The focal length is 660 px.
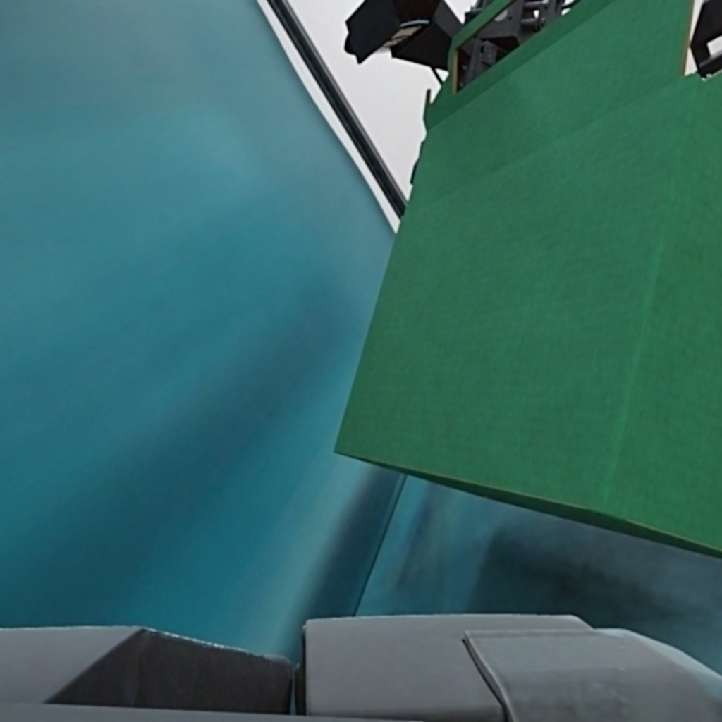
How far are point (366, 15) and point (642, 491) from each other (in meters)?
0.343

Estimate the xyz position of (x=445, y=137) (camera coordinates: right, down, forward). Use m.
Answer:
(0.053, -0.139, 0.408)

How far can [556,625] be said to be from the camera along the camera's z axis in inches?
2.19

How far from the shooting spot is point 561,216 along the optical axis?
277mm

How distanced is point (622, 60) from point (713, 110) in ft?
0.173

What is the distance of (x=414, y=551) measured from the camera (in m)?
0.482

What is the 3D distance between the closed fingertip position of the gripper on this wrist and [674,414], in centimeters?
16.4

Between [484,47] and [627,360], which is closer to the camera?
[627,360]

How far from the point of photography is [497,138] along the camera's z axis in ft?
1.147

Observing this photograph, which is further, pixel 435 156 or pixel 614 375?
pixel 435 156

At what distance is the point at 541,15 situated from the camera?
1.407 ft

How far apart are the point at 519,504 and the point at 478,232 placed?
0.586ft

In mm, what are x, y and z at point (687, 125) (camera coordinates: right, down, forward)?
(115, -83, 232)

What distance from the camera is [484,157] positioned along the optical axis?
35.7 cm

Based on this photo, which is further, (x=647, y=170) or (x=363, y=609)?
(x=363, y=609)

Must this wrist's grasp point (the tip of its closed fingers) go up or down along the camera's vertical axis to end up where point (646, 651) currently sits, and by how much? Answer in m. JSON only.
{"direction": "up", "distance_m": 0.039}

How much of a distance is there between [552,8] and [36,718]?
0.514m

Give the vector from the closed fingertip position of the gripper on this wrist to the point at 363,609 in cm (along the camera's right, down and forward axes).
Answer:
(1.4, 11.3, 33.4)

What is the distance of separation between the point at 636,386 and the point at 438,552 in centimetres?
28.0

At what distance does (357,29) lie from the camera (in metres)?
0.432

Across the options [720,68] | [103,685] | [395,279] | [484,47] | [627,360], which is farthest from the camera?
[720,68]

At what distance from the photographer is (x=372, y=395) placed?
0.386 meters

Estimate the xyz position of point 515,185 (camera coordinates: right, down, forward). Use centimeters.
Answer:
(7.5, -8.5, 31.9)

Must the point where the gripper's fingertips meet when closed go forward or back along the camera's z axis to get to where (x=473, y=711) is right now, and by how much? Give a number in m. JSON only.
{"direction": "back", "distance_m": 0.082}

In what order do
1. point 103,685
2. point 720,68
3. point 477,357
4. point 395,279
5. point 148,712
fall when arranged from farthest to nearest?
1. point 720,68
2. point 395,279
3. point 477,357
4. point 103,685
5. point 148,712

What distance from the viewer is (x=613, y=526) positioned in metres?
0.336

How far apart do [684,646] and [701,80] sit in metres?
0.231
